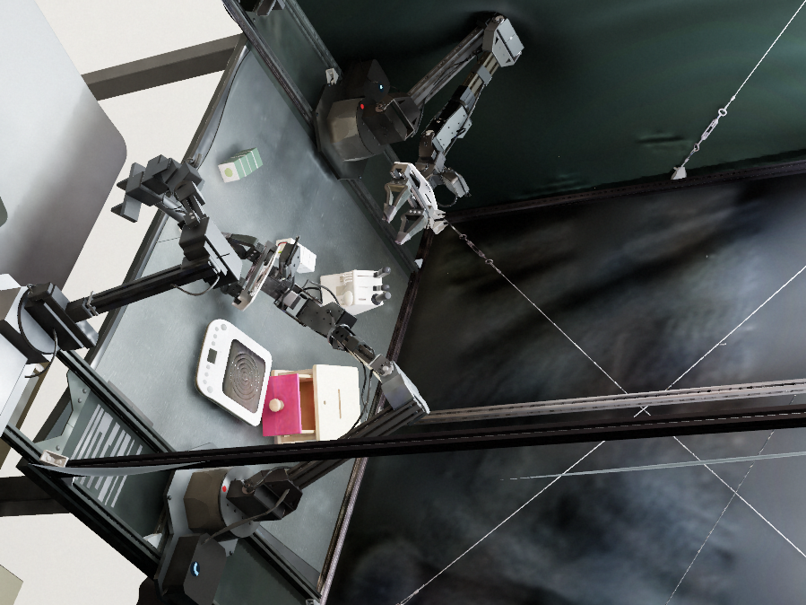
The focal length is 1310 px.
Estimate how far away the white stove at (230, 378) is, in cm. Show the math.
True size ≈ 15.5 cm
Edges: (225, 410), (240, 331)
Size in pixels = √((240 − 225)² + (410 − 331)²) = 80 px
Depth = focal length × true size / size in pixels = 1310 × 15.5 / 80 = 253.8 cm
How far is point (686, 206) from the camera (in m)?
2.88
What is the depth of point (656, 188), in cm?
290.9
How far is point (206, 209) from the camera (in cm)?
243.7
